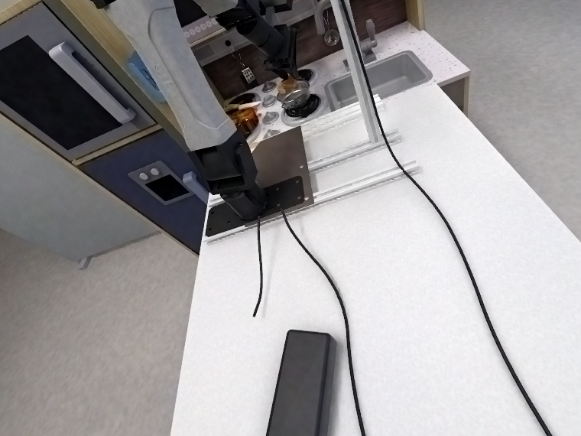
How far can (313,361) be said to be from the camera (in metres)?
0.34

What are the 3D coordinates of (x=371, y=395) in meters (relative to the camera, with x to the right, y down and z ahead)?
(0.090, 0.190, 0.323)

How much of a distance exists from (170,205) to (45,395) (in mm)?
1202

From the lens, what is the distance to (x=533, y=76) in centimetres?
125.1

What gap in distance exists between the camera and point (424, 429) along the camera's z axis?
11.38 inches

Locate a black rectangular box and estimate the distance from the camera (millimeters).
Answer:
[288,424], 314 millimeters

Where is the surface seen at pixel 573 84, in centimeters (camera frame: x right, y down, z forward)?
(128.1, -60.3, 113.7)

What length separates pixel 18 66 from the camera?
0.56 metres

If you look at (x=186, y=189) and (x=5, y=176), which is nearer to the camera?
(x=186, y=189)

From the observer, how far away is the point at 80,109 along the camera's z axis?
0.64m

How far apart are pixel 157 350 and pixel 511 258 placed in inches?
53.73

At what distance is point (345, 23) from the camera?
0.35 m

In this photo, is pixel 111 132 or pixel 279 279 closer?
pixel 279 279

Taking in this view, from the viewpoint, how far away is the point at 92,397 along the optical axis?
1.32m

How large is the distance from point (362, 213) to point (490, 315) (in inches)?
8.35

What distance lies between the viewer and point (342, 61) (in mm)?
858

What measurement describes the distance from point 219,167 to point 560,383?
0.47m

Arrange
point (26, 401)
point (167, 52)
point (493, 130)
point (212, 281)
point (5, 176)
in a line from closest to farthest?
point (167, 52)
point (212, 281)
point (493, 130)
point (5, 176)
point (26, 401)
